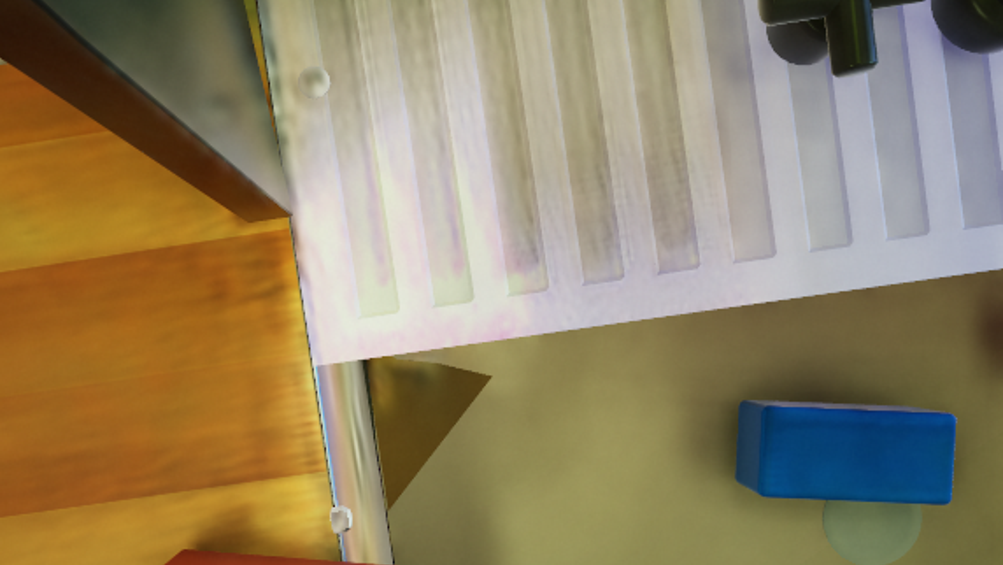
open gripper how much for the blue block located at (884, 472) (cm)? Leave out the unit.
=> 3.1
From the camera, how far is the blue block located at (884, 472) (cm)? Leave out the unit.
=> 26.8
